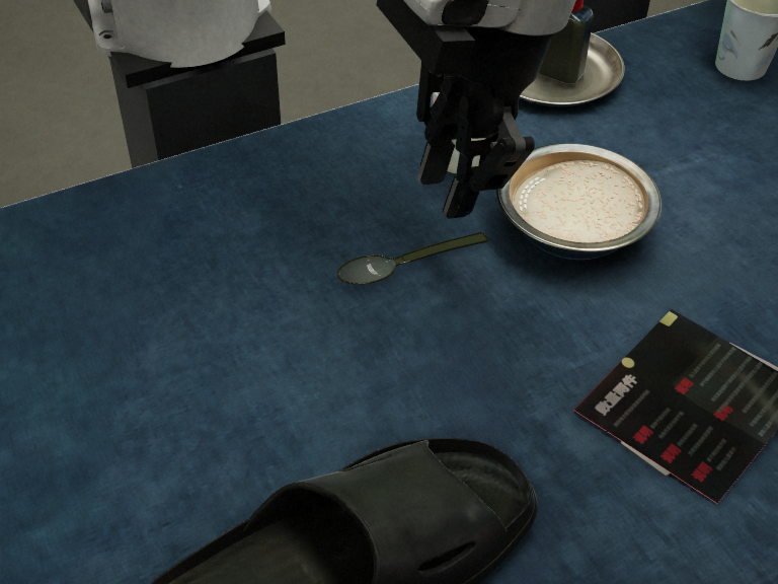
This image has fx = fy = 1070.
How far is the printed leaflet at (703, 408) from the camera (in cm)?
77.6
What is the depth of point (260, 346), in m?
0.826
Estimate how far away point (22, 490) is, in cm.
73.3
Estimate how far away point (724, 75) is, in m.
1.084
